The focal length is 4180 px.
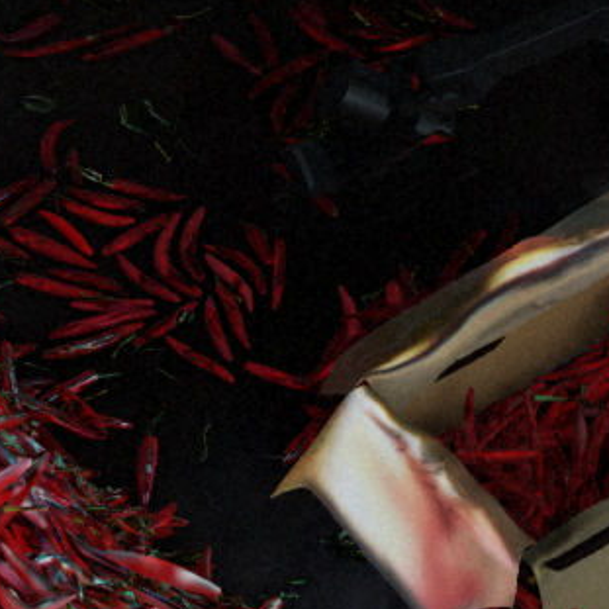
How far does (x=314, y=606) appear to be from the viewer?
447.2 centimetres

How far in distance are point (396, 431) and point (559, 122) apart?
2.655 feet

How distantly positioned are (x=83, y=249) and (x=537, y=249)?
2.042ft

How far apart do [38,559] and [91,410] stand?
1.476 ft

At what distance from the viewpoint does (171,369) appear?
4.749m

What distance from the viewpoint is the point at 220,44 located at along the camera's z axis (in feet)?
16.896

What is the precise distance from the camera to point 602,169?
4.974 meters

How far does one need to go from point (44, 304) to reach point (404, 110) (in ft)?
1.787

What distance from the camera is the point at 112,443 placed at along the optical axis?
4.664 m

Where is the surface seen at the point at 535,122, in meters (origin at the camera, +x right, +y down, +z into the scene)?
(0.278, -0.219, 5.041)

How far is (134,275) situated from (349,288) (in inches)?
9.85

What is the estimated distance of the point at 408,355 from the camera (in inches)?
174.19

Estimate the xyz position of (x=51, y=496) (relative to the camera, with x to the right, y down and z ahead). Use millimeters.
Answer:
(-260, 197, 4288)

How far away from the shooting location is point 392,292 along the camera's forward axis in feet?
15.690

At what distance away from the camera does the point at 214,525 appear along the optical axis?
456.5 cm

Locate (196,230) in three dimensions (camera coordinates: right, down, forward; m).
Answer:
(-0.126, -0.087, 4.901)

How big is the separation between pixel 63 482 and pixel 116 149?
0.781 m

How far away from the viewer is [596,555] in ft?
13.986
